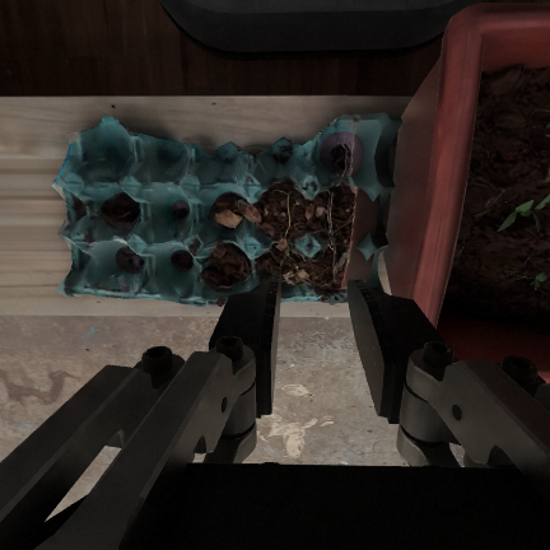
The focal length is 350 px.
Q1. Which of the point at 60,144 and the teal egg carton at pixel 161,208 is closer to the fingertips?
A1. the teal egg carton at pixel 161,208

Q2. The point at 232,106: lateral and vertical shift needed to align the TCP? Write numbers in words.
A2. six centimetres left, eight centimetres up

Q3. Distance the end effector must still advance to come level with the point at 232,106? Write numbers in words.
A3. twenty-one centimetres

